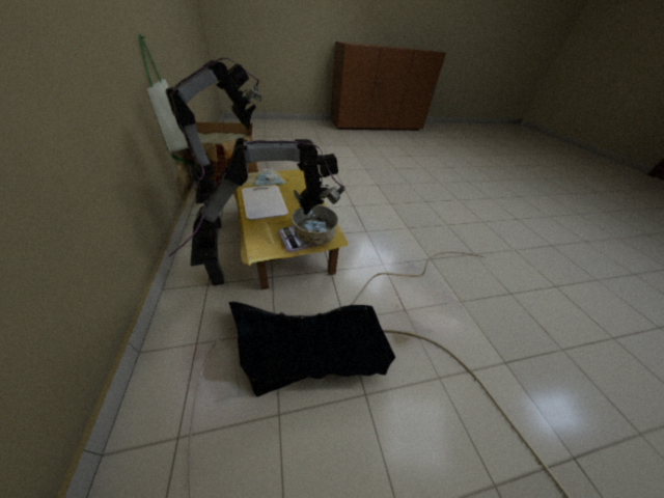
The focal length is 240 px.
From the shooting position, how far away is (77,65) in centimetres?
75.0

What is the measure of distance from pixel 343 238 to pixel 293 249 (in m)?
0.251

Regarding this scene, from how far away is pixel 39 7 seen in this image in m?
0.641

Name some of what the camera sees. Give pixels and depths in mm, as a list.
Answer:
- lilac kitchen scale (294, 241): 1052 mm
- black bag (335, 338): 896 mm
- white cutting board (260, 206): 1250 mm

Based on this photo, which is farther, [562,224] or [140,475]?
[562,224]

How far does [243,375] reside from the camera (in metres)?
0.877

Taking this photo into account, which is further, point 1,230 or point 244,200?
point 244,200

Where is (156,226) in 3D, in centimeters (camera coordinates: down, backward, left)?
(-10.6, -114.1, 83.3)

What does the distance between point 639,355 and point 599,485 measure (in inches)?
26.71

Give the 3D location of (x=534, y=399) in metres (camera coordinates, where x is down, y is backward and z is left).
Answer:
(0.556, -0.888, -0.747)

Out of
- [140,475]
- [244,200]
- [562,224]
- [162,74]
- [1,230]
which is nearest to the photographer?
[1,230]

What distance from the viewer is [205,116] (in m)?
2.242

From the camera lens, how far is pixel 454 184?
2180mm

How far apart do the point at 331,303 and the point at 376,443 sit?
0.536m

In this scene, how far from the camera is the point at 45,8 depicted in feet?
2.152

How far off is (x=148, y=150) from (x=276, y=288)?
2.914 feet

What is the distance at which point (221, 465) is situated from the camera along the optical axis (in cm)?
69.6

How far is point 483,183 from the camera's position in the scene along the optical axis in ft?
7.355
